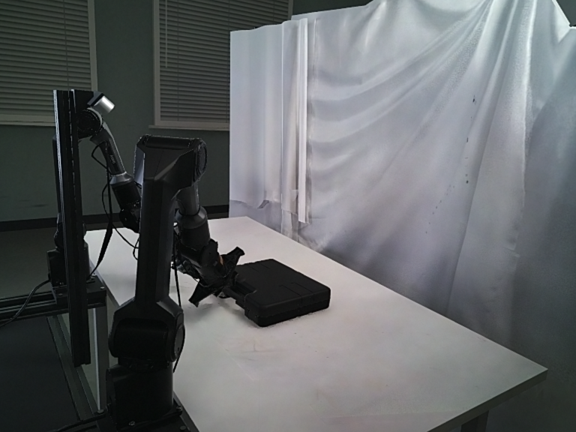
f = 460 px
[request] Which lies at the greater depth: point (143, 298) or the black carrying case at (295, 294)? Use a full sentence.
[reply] Between point (143, 298) and the black carrying case at (295, 294), the more distant from the lens is the black carrying case at (295, 294).
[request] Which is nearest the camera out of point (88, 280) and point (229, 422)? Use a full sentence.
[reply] Point (88, 280) and point (229, 422) differ in depth, and the closer of them is point (229, 422).
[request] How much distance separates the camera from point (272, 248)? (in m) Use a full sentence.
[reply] The camera is separated from point (272, 248) by 1.640 m.
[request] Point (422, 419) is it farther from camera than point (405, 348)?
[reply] No
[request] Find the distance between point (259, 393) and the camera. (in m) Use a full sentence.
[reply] The range from the camera to point (259, 393) is 0.825 m.
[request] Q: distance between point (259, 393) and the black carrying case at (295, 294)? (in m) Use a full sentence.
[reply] Measured in 3D, the distance from point (259, 393) to the black carrying case at (295, 294) is 0.327 m.
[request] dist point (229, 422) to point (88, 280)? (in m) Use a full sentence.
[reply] In the real scene, point (229, 422) and point (88, 280) are separated by 0.643 m, point to point.
